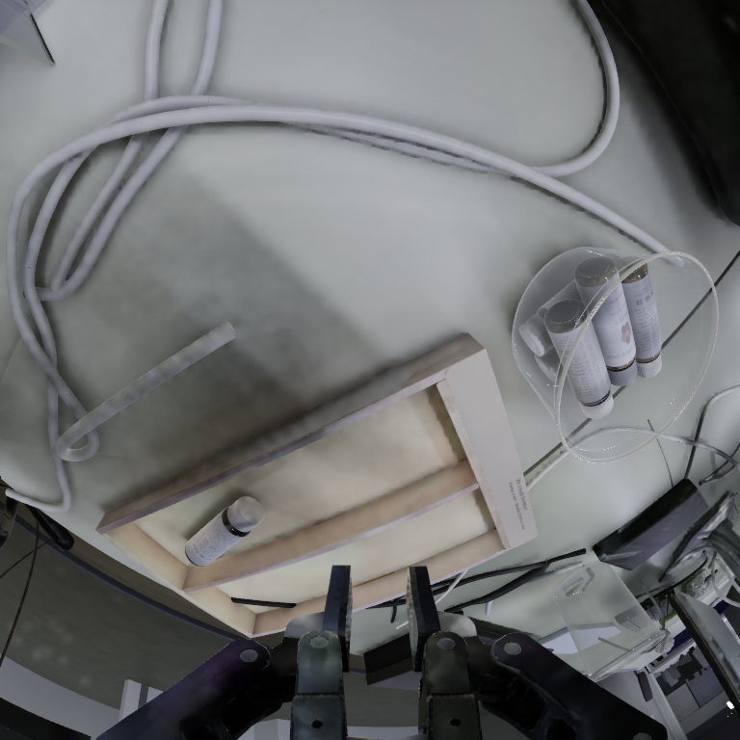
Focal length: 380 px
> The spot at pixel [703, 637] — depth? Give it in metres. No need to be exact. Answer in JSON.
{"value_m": 0.26}
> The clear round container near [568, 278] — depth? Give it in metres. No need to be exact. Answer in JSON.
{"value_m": 0.17}
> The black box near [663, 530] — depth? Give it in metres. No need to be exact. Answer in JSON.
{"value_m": 0.35}
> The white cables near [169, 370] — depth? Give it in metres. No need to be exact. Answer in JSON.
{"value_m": 0.14}
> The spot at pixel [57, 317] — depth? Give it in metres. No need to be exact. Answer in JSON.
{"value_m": 0.17}
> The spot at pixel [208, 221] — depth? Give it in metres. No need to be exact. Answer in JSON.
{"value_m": 0.16}
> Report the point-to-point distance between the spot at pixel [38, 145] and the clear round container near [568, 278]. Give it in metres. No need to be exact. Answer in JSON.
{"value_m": 0.29}
